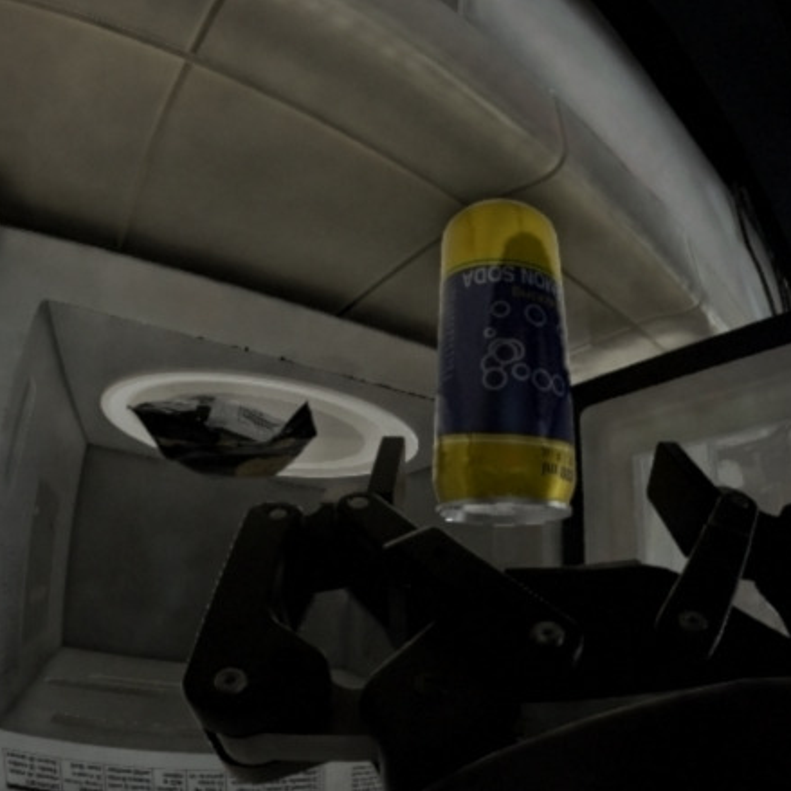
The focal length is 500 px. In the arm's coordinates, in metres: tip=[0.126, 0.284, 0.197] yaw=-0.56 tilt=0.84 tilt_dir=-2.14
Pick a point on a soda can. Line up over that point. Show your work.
Soda can: at (516, 370)
Going straight down, the gripper lands at: (514, 185)
Gap right in the picture ≈ -0.003 m
Gap up in the picture ≈ -0.005 m
Picture right, in the arm's axes = (cos(yaw), sin(yaw)) = (cos(-0.56), sin(-0.56)) = (0.847, -0.531)
Picture up, in the arm's axes = (-sin(yaw), cos(yaw)) = (0.531, 0.847)
Move = gap right × picture right + gap up × picture up = -0.003 × (0.847, -0.531) + (-0.005) × (0.531, 0.847) = (-0.005, -0.003) m
New position = tip + move = (0.126, 0.284) + (-0.005, -0.003) = (0.121, 0.281) m
Length of the move = √((-0.005)² + (-0.003)²) = 0.006 m
Already lined up (within 0.02 m)? 0.006 < 0.02, so yes
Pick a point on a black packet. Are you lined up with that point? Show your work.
Black packet: at (218, 433)
Going straight down, the gripper lands at: (514, 185)
Gap right in the picture ≈ -0.163 m
Gap up in the picture ≈ -0.098 m
Picture right, in the arm's axes = (cos(yaw), sin(yaw)) = (cos(-0.56), sin(-0.56)) = (0.847, -0.531)
Picture up, in the arm's axes = (-sin(yaw), cos(yaw)) = (0.531, 0.847)
Move = gap right × picture right + gap up × picture up = -0.163 × (0.847, -0.531) + (-0.098) × (0.531, 0.847) = (-0.190, 0.004) m
New position = tip + move = (0.126, 0.284) + (-0.190, 0.004) = (-0.064, 0.288) m
Length of the move = √((-0.190)² + 0.004²) = 0.190 m
Lined up (within 0.02 m)? 0.190 ≥ 0.02, so no
